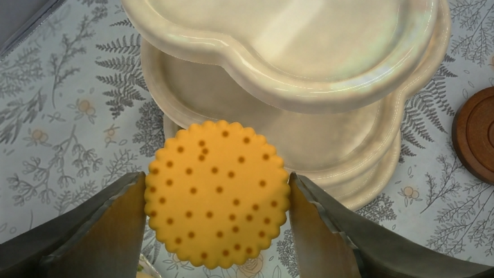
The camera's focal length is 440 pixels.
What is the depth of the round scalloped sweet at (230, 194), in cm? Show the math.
Real size ≈ 4.7 cm
Endpoints: (144, 194), (290, 194)
Apparent size = 290 − 144 = 146 px
Depth = focal length × real size ÷ apparent size = 440 × 4.7 ÷ 146 = 14.2 cm
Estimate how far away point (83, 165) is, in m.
0.473
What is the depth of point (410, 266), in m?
0.071
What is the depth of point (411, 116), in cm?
48.5
